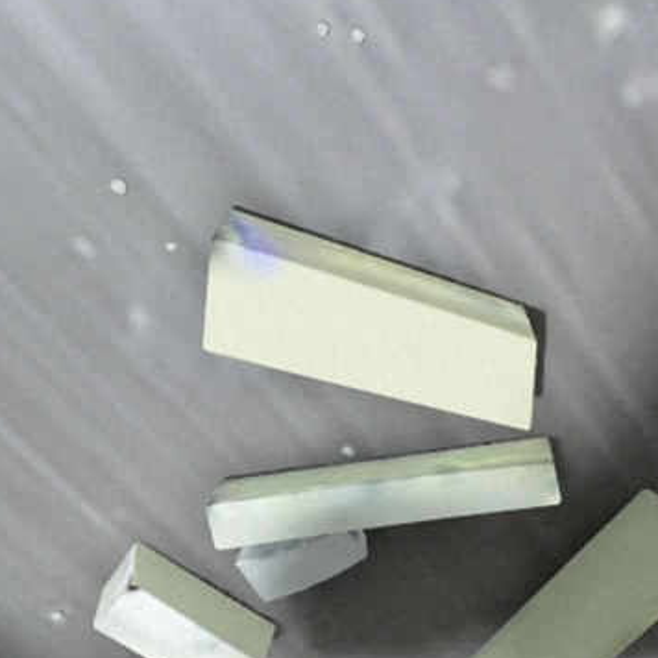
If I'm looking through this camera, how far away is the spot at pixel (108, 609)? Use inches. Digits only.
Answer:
6
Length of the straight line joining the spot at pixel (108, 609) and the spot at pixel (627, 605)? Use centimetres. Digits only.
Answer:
9
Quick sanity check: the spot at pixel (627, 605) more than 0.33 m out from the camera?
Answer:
No
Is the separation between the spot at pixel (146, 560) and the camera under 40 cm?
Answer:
Yes
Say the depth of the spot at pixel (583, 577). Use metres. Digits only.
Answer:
0.16
